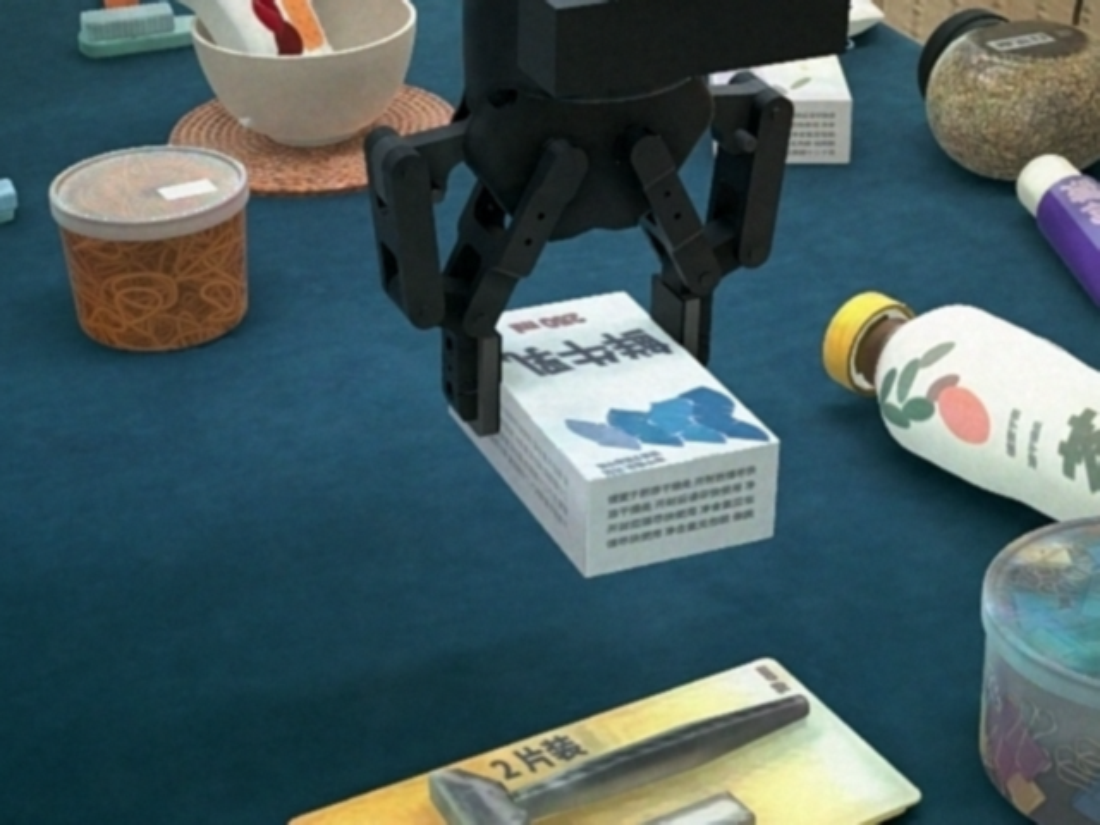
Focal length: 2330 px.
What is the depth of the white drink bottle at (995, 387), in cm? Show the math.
True size ≈ 6.2 cm
Edges: (956, 474), (1022, 330)
Size in pixels = √((1022 - 956)² + (474 - 330)²) = 158 px
Distance = focal length · true size / size in pixels = 2330 · 6.2 / 158 = 91.4 cm
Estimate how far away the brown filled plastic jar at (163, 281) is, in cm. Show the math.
True size ≈ 7.9 cm
Edges: (72, 291), (247, 273)
Size in pixels = √((247 - 72)² + (291 - 273)²) = 176 px
Distance = focal length · true size / size in pixels = 2330 · 7.9 / 176 = 104.6 cm
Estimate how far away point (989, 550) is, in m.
0.892
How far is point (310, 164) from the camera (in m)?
1.230
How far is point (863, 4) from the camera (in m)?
1.391
